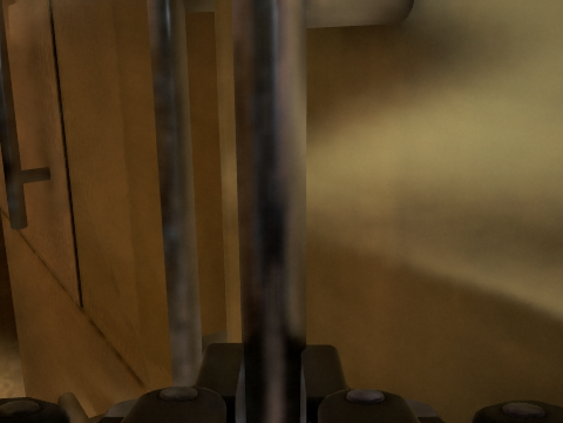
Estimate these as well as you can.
I wonder if point x=496, y=121 is further away from the camera than point x=147, y=162.

No

Out of point x=387, y=190 and point x=169, y=314, which is closer in?

Should be point x=387, y=190.

Between point x=116, y=41 and point x=496, y=121, what's the distance (metres)?

I get 0.274 meters.

Which sits closer to the camera, point x=416, y=91 or point x=116, y=41, in this frame?

Point x=416, y=91, it seems.

Camera-to-point x=331, y=147 range (metres)?

Around 0.152 meters.

I want to know how far point x=416, y=91 is from point x=169, y=314. Answer in metres.

Close to 0.158 meters.

How much distance lies between point x=147, y=162 and point x=387, y=190, point to point (metres)?

0.223 meters

